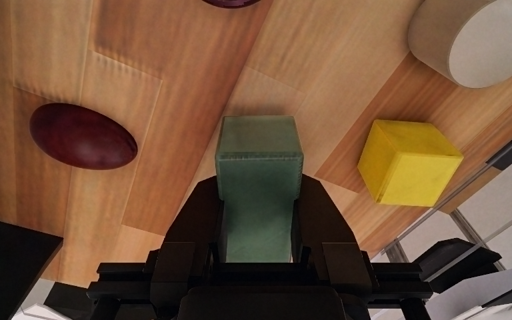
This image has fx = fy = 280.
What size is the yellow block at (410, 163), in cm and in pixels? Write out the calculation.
Physical size ≈ 4.0 cm
Edge pixels: (407, 205), (413, 122)
Apparent size = sqrt((413 - 407)^2 + (205 - 122)^2) = 83 px
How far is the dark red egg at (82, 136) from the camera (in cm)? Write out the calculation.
Physical size ≈ 2.8 cm
Edge pixels: (73, 166), (92, 110)
Apparent size = sqrt((92 - 73)^2 + (166 - 110)^2) = 59 px
Distance = focal length * physical size / apparent size = 280 * 2.8 / 59 = 13.3 cm
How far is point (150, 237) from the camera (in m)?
0.188
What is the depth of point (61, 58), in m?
0.119
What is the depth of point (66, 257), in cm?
20.0
